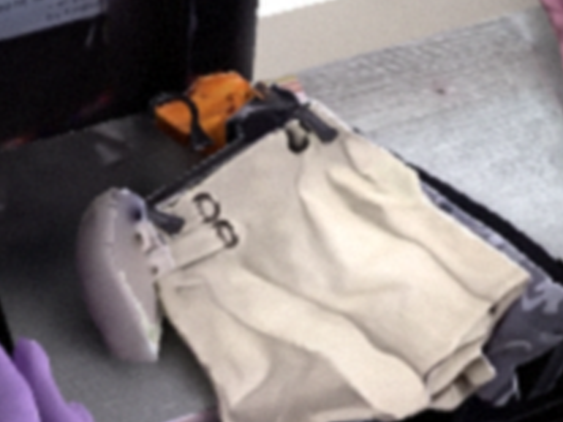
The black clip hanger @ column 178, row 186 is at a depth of 1.35 m.
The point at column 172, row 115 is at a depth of 1.48 m.
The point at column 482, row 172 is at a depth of 1.50 m.
